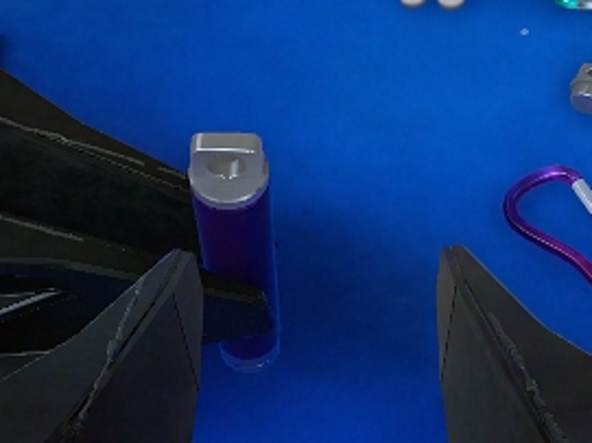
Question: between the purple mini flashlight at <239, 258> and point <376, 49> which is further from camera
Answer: point <376, 49>

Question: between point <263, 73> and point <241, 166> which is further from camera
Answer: point <263, 73>

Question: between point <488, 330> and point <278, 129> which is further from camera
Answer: point <278, 129>

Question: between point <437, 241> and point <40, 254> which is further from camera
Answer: point <437, 241>

